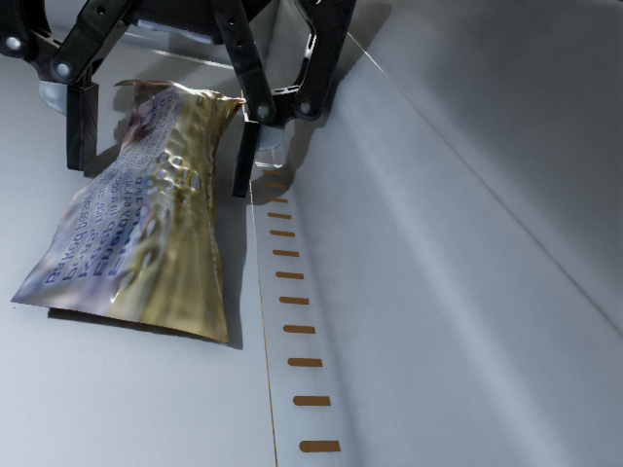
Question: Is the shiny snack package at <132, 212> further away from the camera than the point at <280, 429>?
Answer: yes

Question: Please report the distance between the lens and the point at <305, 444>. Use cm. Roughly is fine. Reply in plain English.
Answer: The point at <305, 444> appears at a camera distance of 13 centimeters.

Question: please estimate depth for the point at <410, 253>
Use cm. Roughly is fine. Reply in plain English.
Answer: The point at <410, 253> lies at roughly 12 centimeters from the camera.

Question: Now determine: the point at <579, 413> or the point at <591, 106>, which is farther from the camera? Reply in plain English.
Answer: Out of the point at <579, 413> and the point at <591, 106>, the one further from the camera is the point at <591, 106>.

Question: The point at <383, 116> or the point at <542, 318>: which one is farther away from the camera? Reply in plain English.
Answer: Depth comparison of the point at <383, 116> and the point at <542, 318>: the farther is the point at <383, 116>.

